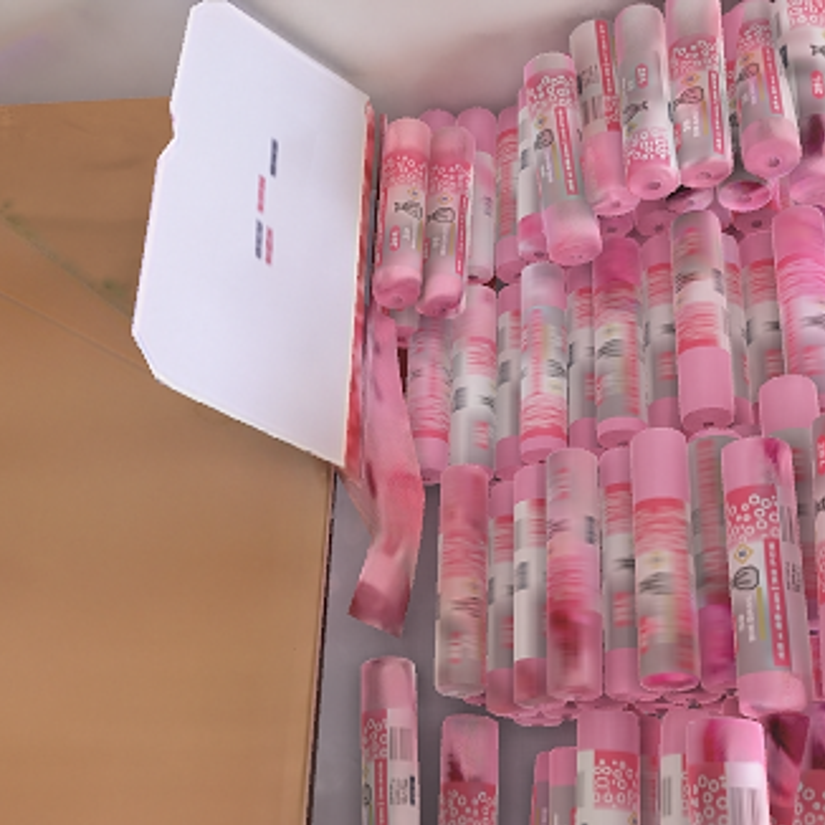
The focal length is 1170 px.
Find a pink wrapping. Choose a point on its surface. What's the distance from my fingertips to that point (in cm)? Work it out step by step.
Where the fingertips would meet: at (383, 800), depth ≈ 11.4 cm
Pink wrapping: at (390, 482), depth ≈ 63.1 cm
Forward = object depth − fingertip depth = 63.1 − 11.4 = 51.7 cm
Right of the fingertips ≈ 0.7 cm
Down from the fingertips ≈ -1.9 cm
Straight-line distance = √(forward² + right² + down²) = √(51.7² + 0.7² + (-1.9)²) = 51.7 cm
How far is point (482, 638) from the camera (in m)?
0.585
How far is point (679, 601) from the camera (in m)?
0.508
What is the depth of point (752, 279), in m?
0.616
